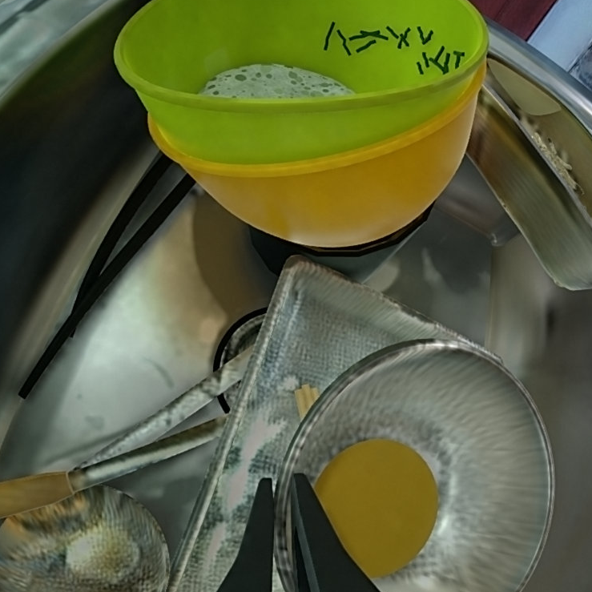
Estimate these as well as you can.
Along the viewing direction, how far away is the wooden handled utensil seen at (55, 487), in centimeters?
The depth is 19.8 centimeters.
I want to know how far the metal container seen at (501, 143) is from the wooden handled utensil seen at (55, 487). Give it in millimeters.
My estimate is 378 millimeters.
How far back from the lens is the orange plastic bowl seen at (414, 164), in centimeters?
It's 18.8 centimeters away.
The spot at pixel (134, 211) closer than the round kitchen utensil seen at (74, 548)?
no
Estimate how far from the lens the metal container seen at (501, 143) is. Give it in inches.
The metal container seen at (501, 143) sits about 10.1 inches away.
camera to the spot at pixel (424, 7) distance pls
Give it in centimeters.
22.7 centimeters or so.
